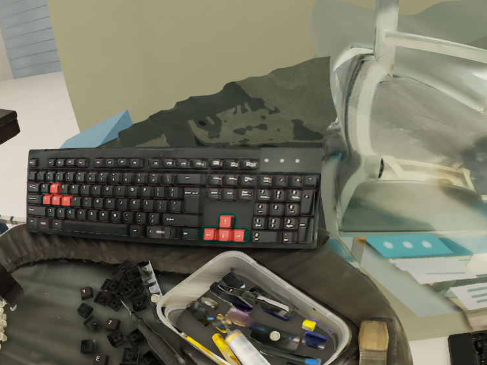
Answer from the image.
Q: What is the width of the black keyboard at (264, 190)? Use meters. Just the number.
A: 0.128
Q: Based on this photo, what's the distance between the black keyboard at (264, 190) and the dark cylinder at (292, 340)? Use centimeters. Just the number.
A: 18.4
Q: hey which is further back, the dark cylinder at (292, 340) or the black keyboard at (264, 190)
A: black keyboard
